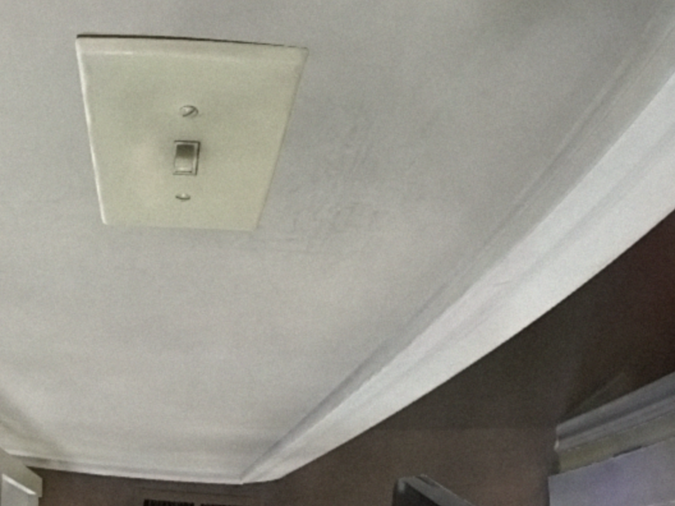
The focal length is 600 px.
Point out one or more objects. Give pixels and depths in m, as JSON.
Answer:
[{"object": "light switch", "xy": [156, 87], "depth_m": 0.196}]

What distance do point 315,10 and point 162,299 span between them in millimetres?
247

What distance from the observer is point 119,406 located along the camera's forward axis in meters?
0.660

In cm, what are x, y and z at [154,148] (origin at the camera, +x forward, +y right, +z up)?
(22.7, -7.1, 4.2)

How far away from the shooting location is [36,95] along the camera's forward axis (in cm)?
20.0

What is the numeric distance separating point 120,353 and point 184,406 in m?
0.202

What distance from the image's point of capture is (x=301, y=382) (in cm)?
57.0

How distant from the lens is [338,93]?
0.719ft

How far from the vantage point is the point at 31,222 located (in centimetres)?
28.1

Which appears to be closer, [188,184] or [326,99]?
[326,99]

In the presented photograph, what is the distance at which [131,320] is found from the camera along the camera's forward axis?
0.408 metres

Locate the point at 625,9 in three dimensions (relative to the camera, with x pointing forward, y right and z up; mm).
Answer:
(188, 107, 82)

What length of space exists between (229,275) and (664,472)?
1.144 metres

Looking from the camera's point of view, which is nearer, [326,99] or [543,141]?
[326,99]

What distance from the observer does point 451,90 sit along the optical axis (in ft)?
0.727

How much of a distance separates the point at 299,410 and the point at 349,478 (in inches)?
30.02

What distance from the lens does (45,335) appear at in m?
0.434
